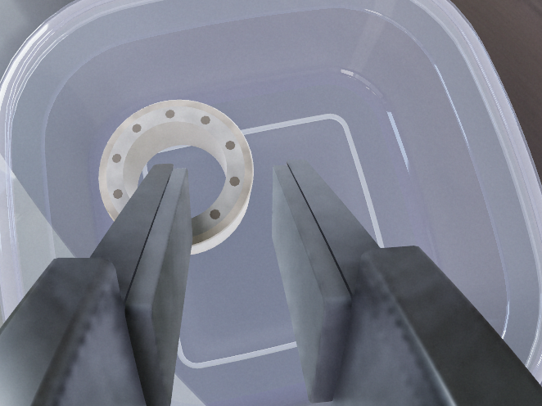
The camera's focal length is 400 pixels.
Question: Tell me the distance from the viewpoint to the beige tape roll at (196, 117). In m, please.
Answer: 0.103 m

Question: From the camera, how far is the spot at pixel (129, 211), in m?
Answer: 0.060 m

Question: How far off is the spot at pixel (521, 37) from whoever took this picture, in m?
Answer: 0.152 m

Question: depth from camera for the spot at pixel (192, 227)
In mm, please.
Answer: 97 mm

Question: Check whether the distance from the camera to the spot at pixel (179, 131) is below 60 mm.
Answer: nope

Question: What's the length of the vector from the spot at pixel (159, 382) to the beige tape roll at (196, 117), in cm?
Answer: 7.5 cm

